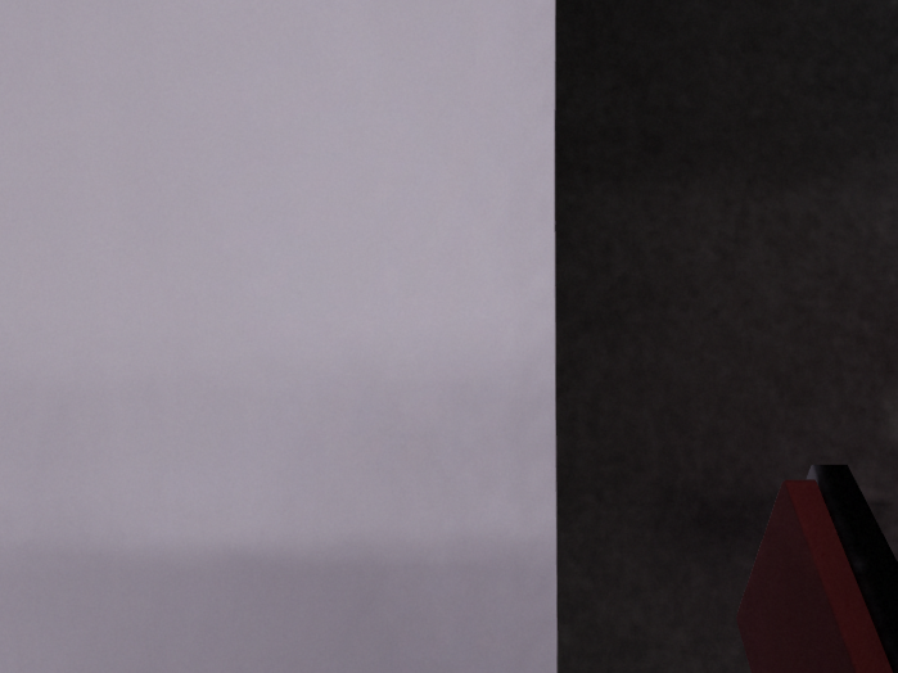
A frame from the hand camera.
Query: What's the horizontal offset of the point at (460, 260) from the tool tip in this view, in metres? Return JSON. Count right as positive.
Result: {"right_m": 0.020}
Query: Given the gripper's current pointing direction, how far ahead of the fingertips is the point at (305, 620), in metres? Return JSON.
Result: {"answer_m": 0.047}
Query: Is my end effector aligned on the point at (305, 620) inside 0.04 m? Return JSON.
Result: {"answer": false}
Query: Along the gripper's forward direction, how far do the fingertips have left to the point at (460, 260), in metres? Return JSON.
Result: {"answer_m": 0.099}
